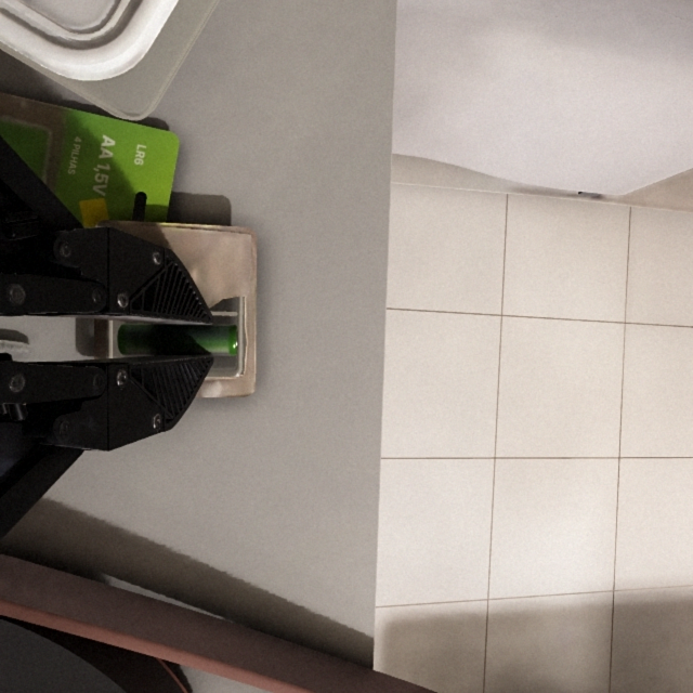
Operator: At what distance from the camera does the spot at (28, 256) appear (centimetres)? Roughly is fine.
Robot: Approximately 10 centimetres.
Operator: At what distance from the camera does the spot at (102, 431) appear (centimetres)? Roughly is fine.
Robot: Approximately 12 centimetres.
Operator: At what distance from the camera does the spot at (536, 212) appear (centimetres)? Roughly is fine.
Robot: Approximately 137 centimetres.
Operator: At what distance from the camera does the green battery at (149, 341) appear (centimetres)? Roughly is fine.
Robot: Approximately 19 centimetres.
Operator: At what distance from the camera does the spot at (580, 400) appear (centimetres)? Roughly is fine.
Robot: Approximately 140 centimetres.
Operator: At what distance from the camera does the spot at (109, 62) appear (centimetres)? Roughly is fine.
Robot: Approximately 14 centimetres.
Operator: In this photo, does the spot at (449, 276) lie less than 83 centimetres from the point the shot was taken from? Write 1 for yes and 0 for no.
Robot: 0
